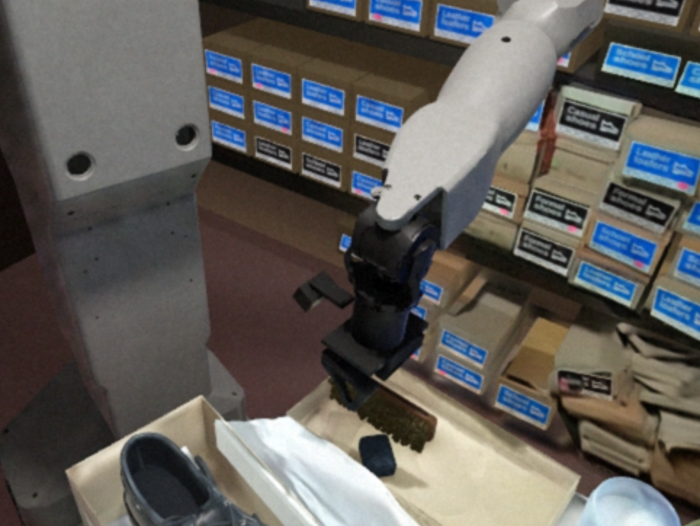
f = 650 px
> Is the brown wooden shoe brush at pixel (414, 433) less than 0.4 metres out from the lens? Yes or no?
No.
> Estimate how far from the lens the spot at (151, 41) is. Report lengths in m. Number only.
0.65
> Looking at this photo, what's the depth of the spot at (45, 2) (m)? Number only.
0.57
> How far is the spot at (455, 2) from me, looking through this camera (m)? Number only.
1.35
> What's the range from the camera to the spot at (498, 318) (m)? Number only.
1.76
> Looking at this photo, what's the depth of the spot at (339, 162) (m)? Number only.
1.72
